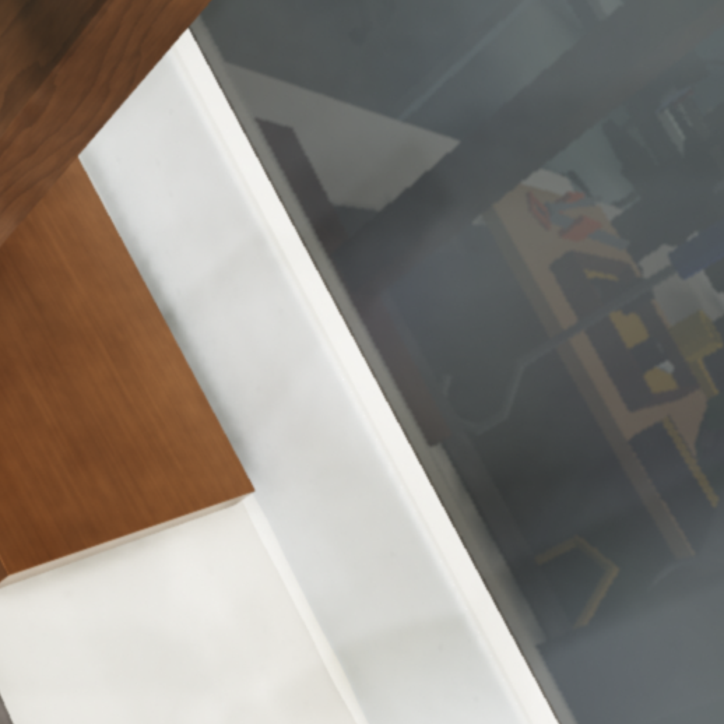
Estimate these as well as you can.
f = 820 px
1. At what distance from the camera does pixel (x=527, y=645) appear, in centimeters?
23.7
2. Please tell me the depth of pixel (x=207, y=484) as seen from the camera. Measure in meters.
0.250
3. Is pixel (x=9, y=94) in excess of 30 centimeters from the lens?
nope
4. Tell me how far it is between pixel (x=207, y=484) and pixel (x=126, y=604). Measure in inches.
1.7
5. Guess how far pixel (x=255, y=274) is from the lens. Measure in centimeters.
26.7
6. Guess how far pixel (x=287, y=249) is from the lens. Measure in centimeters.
26.7
